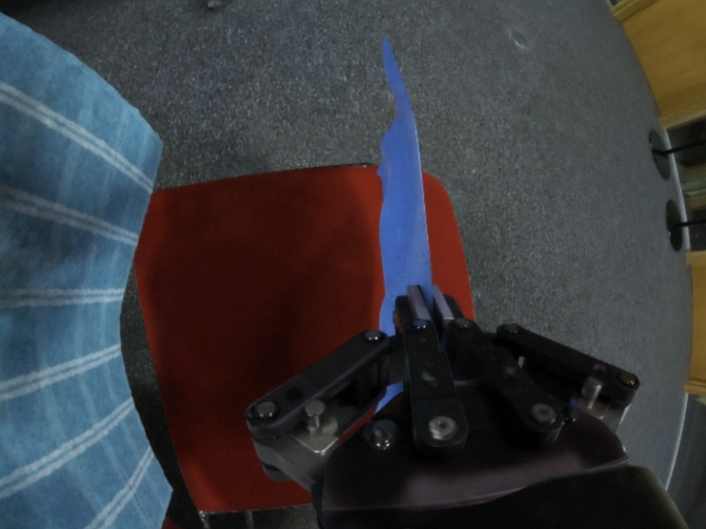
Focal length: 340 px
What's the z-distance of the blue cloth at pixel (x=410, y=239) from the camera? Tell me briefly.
Maybe 217 mm.
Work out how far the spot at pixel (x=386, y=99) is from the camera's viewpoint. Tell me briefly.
933 mm or so.
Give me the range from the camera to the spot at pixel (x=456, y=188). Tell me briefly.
Around 979 mm.
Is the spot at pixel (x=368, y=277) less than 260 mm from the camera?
no
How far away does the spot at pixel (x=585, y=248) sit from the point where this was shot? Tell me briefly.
Estimated at 1155 mm.
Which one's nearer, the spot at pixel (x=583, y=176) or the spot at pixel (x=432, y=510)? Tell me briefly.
The spot at pixel (x=432, y=510) is nearer the lens.
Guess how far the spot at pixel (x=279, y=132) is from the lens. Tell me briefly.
Looks like 838 mm.
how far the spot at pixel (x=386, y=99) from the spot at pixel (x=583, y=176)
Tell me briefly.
Best guess: 929 mm.
